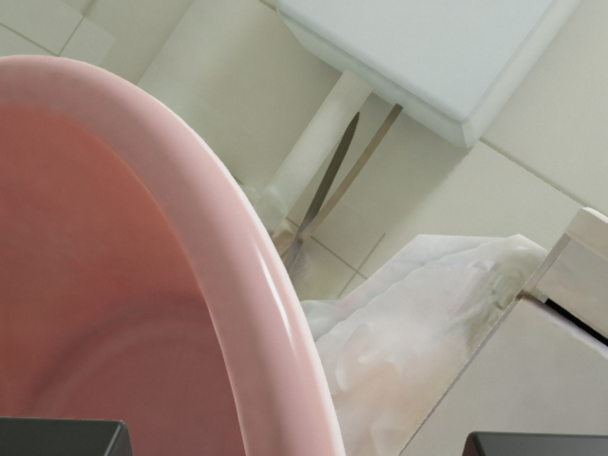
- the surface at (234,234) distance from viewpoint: 12.0 centimetres
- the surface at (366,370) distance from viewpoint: 63.3 centimetres
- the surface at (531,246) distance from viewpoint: 62.9 centimetres
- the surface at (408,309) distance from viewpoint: 63.9 centimetres
